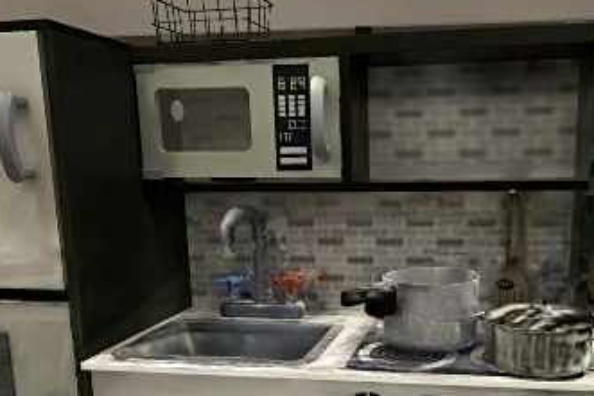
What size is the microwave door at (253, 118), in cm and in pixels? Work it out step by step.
Actual size ≈ 27.3 cm
Endpoints: (140, 121), (340, 116)
Apparent size = √((340 − 140)² + (121 − 116)²) = 200 px
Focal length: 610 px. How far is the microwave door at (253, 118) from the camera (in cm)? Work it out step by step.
Distance = focal length × actual size ÷ apparent size = 610 × 27.3 ÷ 200 = 83.3 cm
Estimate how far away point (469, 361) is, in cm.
70.0
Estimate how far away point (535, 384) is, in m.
0.64
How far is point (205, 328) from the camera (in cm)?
88.2
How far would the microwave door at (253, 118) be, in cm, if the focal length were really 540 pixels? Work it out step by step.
Distance = focal length × actual size ÷ apparent size = 540 × 27.3 ÷ 200 = 73.7 cm
